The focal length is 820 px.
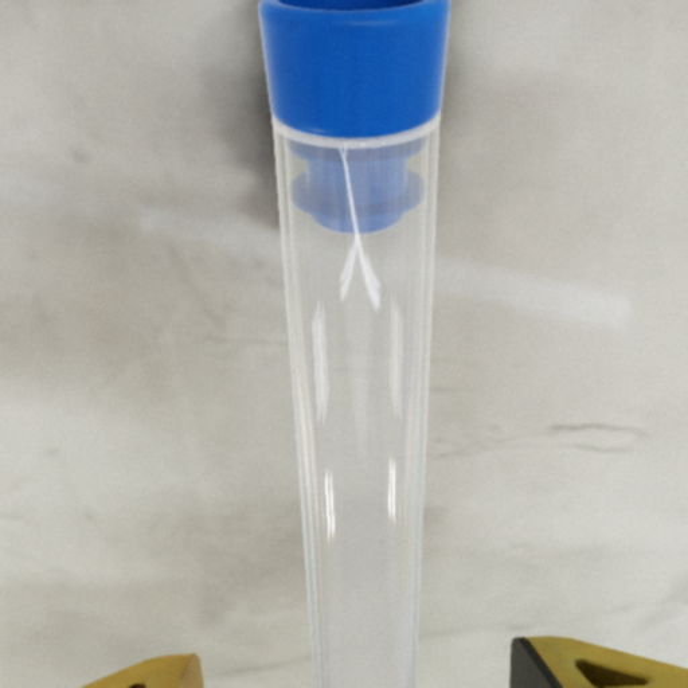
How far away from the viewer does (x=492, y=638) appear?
0.430ft

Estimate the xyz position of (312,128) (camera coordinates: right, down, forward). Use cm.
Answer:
(-0.3, -1.8, 6.8)

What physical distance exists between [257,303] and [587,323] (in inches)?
1.56

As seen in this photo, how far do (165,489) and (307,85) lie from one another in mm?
62

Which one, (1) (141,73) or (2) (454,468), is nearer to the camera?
(1) (141,73)

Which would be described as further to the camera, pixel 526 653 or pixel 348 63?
pixel 526 653

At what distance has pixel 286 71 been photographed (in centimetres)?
6.6

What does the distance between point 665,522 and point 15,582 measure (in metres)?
0.09

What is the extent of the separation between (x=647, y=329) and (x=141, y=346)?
0.199 ft

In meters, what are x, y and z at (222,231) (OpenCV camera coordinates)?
(-0.013, -0.012, 0.088)

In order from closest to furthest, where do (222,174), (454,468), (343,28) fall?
(343,28) < (222,174) < (454,468)

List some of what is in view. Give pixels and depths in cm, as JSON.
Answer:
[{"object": "clear test tube", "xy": [372, 332], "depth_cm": 7.8}]

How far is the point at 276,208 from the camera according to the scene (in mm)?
87

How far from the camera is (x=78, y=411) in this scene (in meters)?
0.10

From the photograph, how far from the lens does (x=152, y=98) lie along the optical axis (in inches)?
3.13

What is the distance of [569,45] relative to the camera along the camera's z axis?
7.9 centimetres

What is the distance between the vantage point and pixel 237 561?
0.12m

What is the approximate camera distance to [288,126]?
7.0cm
